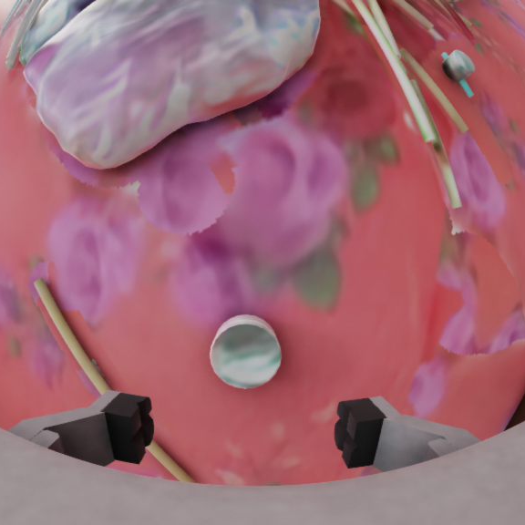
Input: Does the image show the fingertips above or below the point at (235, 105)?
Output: below
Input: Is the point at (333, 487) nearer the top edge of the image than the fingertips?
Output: no
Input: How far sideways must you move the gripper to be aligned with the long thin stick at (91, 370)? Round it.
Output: 11 centimetres to the left
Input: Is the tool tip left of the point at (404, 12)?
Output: yes
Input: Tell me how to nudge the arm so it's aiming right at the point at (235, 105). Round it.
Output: 1 centimetre to the left; 16 centimetres up
